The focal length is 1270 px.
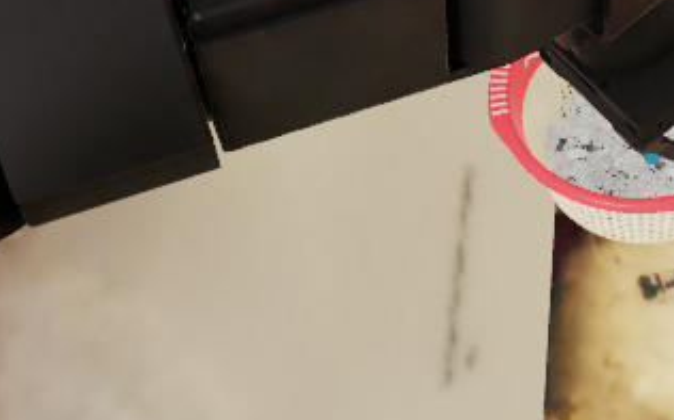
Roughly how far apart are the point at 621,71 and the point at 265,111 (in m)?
0.188

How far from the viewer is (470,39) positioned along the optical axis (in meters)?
0.526

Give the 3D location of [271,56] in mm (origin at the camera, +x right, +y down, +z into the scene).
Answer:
(-25, -59, 489)

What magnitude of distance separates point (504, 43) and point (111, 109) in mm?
166

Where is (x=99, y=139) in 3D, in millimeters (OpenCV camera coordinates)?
(-88, -26, 472)

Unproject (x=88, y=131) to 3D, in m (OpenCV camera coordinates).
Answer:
(-0.091, -0.029, 0.471)

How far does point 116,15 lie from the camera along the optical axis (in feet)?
1.527

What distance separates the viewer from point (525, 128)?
70.8 centimetres

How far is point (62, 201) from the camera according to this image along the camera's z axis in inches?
19.06

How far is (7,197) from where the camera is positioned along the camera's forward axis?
1.621 ft

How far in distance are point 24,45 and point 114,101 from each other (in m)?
0.037

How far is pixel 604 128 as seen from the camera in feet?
2.405

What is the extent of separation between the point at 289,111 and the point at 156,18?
2.88 inches

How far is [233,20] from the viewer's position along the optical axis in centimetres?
47.9

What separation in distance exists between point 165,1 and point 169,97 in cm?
3.5

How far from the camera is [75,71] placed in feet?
1.530

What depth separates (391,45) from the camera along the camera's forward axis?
19.91 inches

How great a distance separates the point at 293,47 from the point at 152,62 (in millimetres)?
55
